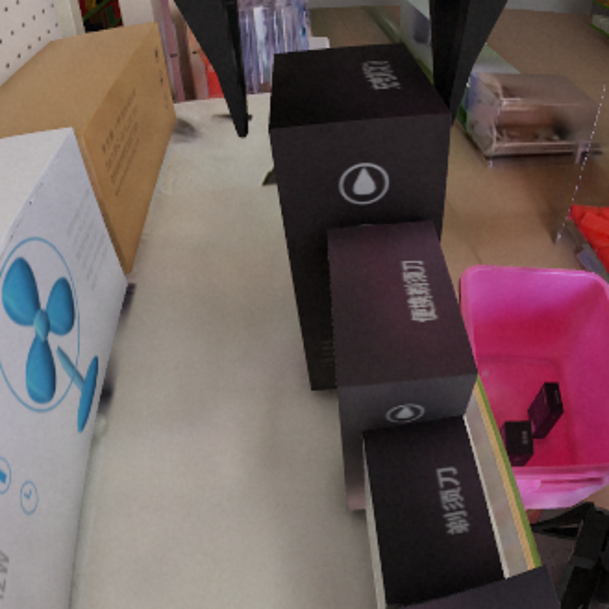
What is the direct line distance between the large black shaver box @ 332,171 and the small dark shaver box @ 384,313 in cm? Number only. 5.6
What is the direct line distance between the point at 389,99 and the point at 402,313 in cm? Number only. 7.9
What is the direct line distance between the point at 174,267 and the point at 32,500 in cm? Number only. 20.9
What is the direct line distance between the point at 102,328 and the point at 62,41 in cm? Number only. 34.4
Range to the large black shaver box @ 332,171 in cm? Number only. 17.3
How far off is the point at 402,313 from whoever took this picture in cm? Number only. 15.8
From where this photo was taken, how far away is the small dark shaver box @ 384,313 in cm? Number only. 15.9
